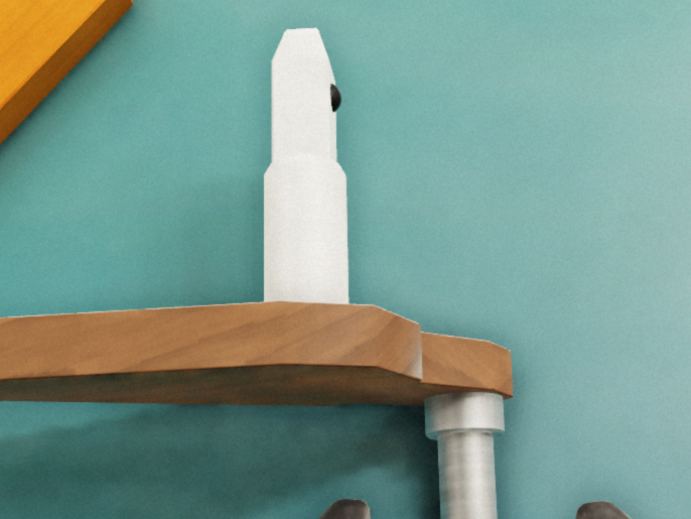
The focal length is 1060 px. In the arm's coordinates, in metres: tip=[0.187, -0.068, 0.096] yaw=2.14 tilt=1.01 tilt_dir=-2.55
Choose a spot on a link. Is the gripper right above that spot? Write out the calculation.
Link: pixel (27, 54)
Spot straight below the gripper: (474, 506)
Offset right in the image ≈ -0.064 m
Offset up in the image ≈ 0.066 m
Image right, in the arm's axes = (cos(yaw), sin(yaw)) = (cos(2.14), sin(2.14)) = (-0.539, 0.842)
Image up, in the arm's axes = (-sin(yaw), cos(yaw)) = (-0.842, -0.539)
Move = offset right * image right + offset up * image up = -0.064 * (-0.539, 0.842) + 0.066 * (-0.842, -0.539) = (-0.021, -0.089) m
New position = tip + move = (0.187, -0.068) + (-0.021, -0.089) = (0.166, -0.157) m
Length of the move = sqrt((-0.021)^2 + (-0.089)^2) = 0.091 m
Lined up (within 0.02 m)? 0.091 >= 0.02, so no
